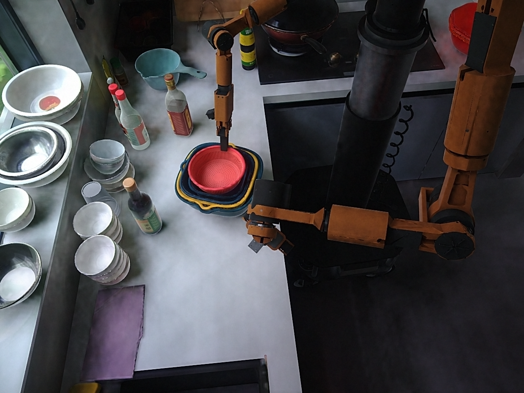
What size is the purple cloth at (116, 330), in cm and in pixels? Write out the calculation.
Actual span ≈ 24.6 cm
Edges: (106, 380), (126, 286)
Span in pixels = √((126 - 106)² + (380 - 286)²) = 96 px
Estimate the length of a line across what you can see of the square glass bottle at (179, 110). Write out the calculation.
Actual span ≈ 7.3 cm
Edges: (168, 114), (188, 108)
Span in pixels = √((188 - 168)² + (114 - 108)²) = 21 px
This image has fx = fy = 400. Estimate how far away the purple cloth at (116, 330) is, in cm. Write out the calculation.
Distance from the camera = focal length · actual span / span in pixels = 400 · 24.6 / 96 = 102.5 cm
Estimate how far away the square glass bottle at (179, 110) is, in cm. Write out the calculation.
Distance from the camera = focal length · actual span / span in pixels = 400 · 7.3 / 21 = 139.0 cm
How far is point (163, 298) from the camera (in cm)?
112.7
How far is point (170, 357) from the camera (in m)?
1.038
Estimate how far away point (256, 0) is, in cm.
105.5
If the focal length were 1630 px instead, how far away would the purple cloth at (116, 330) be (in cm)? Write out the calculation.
Distance from the camera = focal length · actual span / span in pixels = 1630 · 24.6 / 96 = 417.7 cm
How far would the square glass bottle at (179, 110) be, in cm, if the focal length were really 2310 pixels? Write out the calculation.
Distance from the camera = focal length · actual span / span in pixels = 2310 · 7.3 / 21 = 803.0 cm
